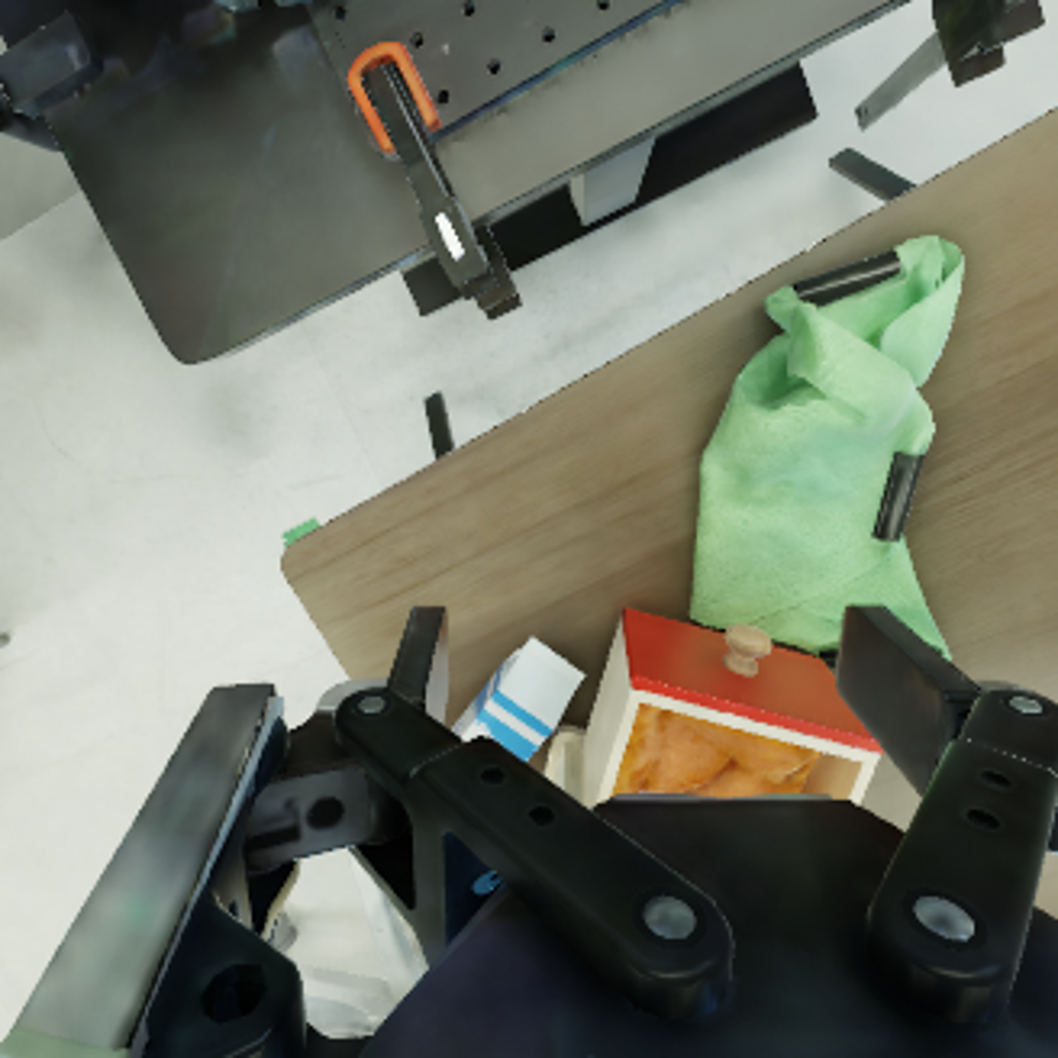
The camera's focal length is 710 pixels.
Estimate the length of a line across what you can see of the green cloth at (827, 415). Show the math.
Actual size ≈ 20.7 cm
Endpoints: (819, 657), (832, 271)
Size in pixels = √((832 − 819)² + (657 − 271)²) = 386 px
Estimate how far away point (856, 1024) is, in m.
0.064
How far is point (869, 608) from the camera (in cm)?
14.7
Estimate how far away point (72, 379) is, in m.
1.187
